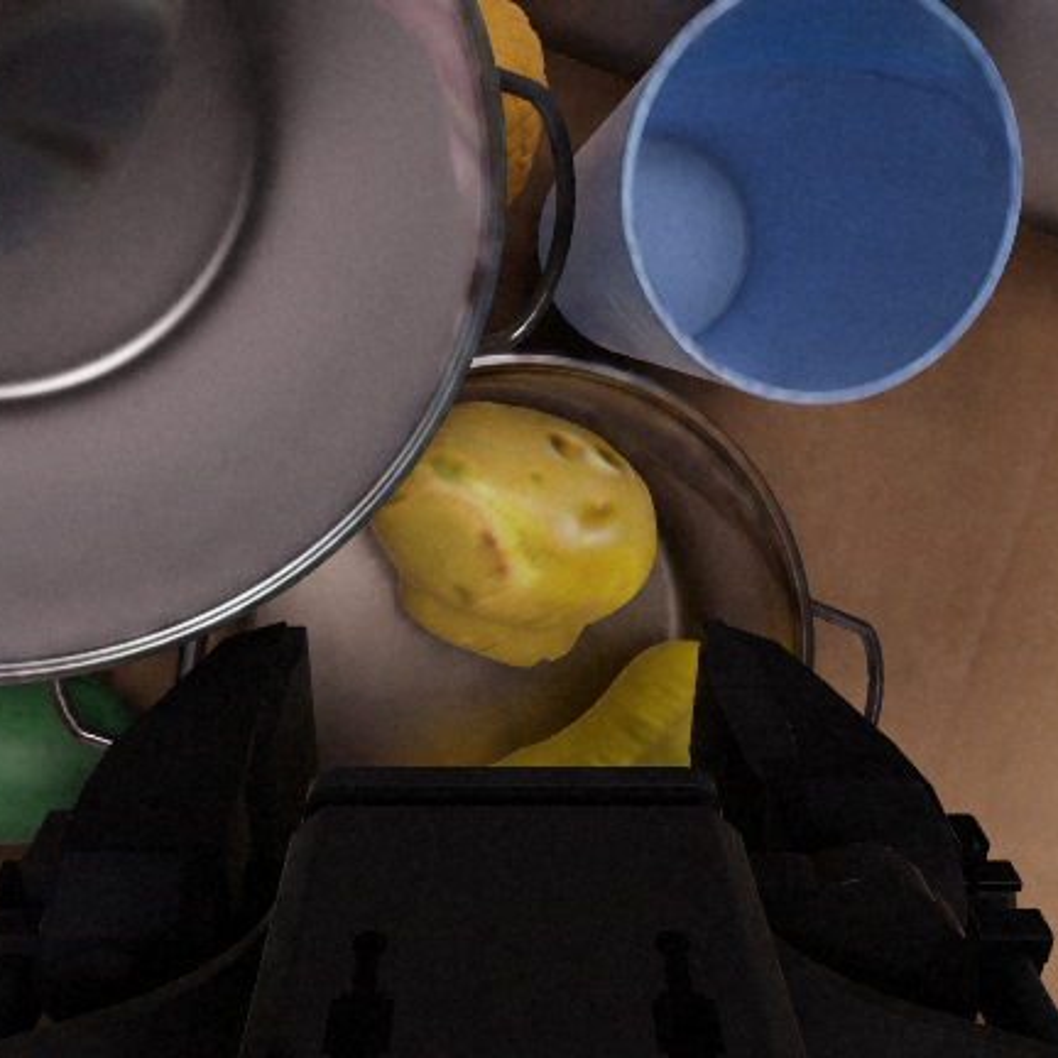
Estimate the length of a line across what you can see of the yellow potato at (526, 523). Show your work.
True size ≈ 4.0 cm
Opposite edges: (443, 640), (592, 432)
Size in pixels = √((592 − 443)² + (640 − 432)²) = 256 px
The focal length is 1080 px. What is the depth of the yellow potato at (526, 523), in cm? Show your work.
Distance = focal length × true size / size in pixels = 1080 × 4.0 / 256 = 16.9 cm
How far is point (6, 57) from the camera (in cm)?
14.2
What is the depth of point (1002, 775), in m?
0.21
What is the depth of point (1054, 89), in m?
0.14
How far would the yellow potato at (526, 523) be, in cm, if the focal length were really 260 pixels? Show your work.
Distance = focal length × true size / size in pixels = 260 × 4.0 / 256 = 4.1 cm
